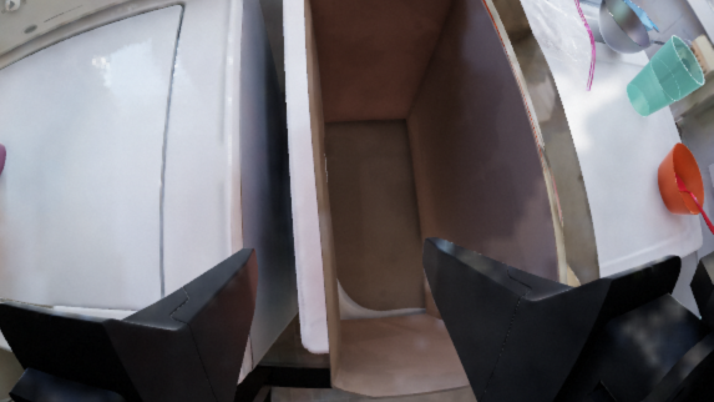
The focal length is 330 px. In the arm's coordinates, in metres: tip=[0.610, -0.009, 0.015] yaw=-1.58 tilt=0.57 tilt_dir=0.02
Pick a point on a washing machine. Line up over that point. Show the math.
Washing machine: at (81, 216)
Where the gripper would land: (335, 264)
Offset right in the picture ≈ -0.309 m
Offset up in the picture ≈ 0.065 m
Picture right, in the arm's axes = (cos(yaw), sin(yaw)) = (cos(-1.58), sin(-1.58)) = (-0.009, -1.000)
Picture up, in the arm's axes = (-sin(yaw), cos(yaw)) = (1.000, -0.009)
Move = offset right · picture right + offset up · picture up = -0.309 · (-0.009, -1.000) + 0.065 · (1.000, -0.009) = (0.068, 0.308) m
Goal = tip + move = (0.610, -0.009) + (0.068, 0.308) = (0.678, 0.299) m
Distance to move = √(0.068² + 0.308²) = 0.315 m
Lined up before the move (within 0.02 m)? 0.315 ≥ 0.02, so no
